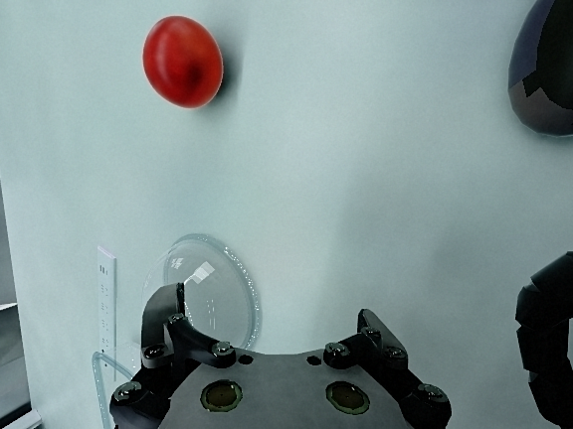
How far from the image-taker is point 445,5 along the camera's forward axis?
17.9 centimetres

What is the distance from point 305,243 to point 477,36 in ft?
0.615

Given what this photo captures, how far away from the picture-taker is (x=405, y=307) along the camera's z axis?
0.222 meters

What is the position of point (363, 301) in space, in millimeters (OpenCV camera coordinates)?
(65, 76, 237)

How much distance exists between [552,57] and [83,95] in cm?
54.6

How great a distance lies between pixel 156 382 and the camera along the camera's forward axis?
10.5 centimetres

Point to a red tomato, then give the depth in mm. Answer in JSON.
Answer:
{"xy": [171, 61], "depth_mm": 214}

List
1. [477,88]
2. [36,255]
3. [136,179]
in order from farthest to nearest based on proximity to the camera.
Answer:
[36,255]
[136,179]
[477,88]

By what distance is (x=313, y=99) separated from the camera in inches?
8.94

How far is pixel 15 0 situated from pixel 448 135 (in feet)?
2.600

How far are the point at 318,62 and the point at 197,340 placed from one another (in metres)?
0.222

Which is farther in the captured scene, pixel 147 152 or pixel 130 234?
pixel 130 234

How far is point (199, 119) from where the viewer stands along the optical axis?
0.951 ft

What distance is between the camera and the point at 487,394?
0.678 feet

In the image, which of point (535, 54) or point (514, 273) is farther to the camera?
point (514, 273)

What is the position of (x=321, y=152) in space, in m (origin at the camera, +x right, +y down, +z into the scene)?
(0.029, -0.054, 0.232)

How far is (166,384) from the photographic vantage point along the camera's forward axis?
0.112 metres

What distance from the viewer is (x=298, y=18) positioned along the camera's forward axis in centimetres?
22.1
